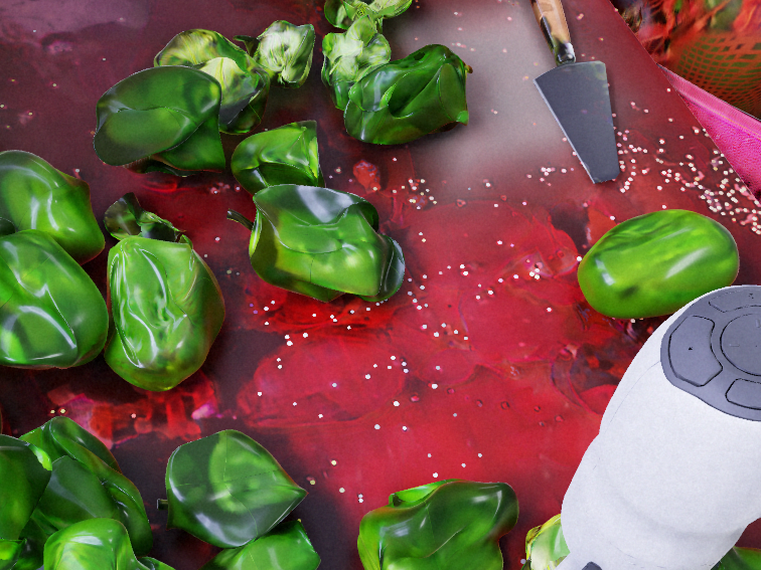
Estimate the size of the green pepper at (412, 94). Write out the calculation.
Physical size ≈ 11.1 cm
Edges: (343, 114), (465, 80)
Apparent size = √((465 − 343)² + (114 − 80)²) = 127 px
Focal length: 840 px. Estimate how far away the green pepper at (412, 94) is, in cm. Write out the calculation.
Depth = focal length × physical size / apparent size = 840 × 11.1 / 127 = 73.4 cm
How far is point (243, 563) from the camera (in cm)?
52.0
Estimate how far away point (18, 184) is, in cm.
62.3
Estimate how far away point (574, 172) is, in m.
0.759
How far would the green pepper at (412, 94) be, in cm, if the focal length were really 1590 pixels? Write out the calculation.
Depth = focal length × physical size / apparent size = 1590 × 11.1 / 127 = 139.0 cm
